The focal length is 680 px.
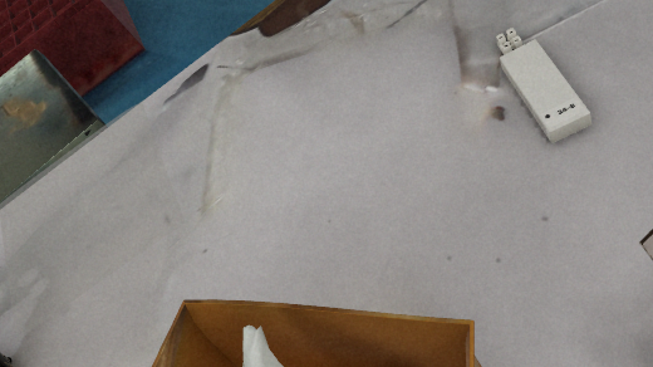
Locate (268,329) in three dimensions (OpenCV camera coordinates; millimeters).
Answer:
(-41, 103, 474)

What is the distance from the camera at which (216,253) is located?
2.184 ft

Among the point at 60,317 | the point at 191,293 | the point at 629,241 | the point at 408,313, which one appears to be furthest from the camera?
the point at 60,317

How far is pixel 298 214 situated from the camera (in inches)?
25.62

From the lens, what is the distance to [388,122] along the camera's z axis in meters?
0.663

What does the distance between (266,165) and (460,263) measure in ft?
0.760

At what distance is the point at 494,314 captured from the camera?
53.3 cm

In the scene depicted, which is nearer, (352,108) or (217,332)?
(217,332)

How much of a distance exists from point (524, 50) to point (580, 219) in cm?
16.6

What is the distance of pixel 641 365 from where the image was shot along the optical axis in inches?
18.83

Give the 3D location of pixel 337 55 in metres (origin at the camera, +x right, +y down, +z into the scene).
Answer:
(0.011, -0.137, 0.734)

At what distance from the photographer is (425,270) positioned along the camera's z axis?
0.572 meters

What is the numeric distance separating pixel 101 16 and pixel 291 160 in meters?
1.728

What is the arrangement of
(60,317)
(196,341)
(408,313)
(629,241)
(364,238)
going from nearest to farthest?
(196,341) → (629,241) → (408,313) → (364,238) → (60,317)

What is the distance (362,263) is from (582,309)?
7.07 inches

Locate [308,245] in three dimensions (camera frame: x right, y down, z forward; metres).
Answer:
(-0.017, 0.058, 0.629)

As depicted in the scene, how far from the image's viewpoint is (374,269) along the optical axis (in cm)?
59.1

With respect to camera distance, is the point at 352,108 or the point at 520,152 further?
the point at 352,108

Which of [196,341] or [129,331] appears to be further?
[129,331]

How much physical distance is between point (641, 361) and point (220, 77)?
522 millimetres

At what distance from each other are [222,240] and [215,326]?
0.194 metres

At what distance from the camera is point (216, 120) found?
29.86 inches

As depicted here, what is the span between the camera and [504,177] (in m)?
0.587
